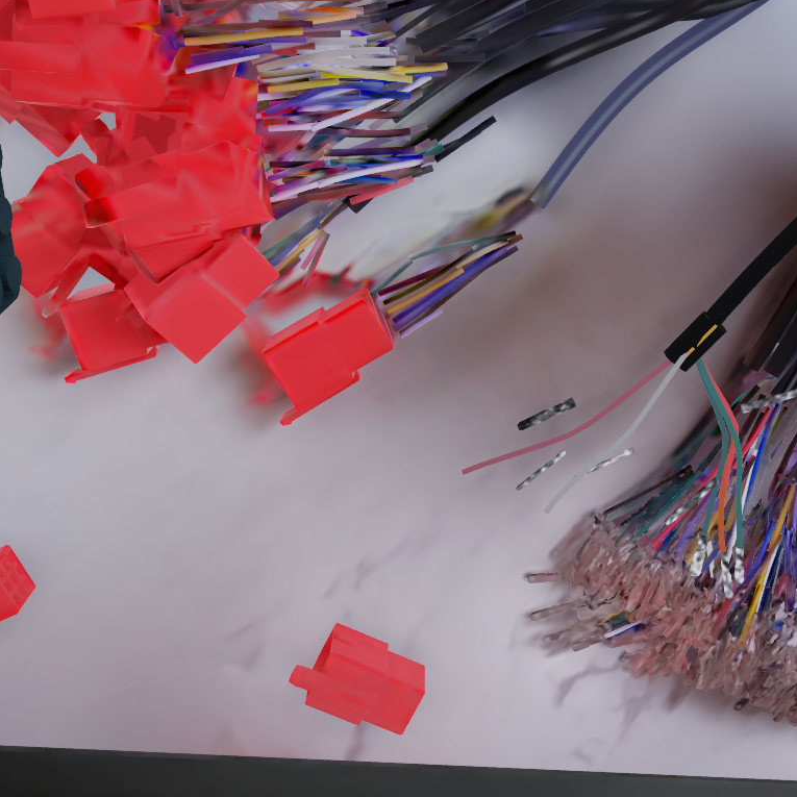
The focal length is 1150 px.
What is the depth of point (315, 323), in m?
0.28
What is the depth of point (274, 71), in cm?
25.6
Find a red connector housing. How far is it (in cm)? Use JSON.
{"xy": [320, 343], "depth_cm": 27.9}
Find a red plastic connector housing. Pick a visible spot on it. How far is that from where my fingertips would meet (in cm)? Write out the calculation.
Where the fingertips would meet: at (514, 152), depth ≈ 11.1 cm
Red plastic connector housing: at (372, 692), depth ≈ 31.0 cm
Forward = object depth - fingertip depth = 31.0 - 11.1 = 19.9 cm
Right of the fingertips ≈ -3.6 cm
Down from the fingertips ≈ 10.3 cm
Straight-line distance = √(forward² + right² + down²) = √(19.9² + (-3.6)² + 10.3²) = 22.7 cm
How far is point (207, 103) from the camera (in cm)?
25.0
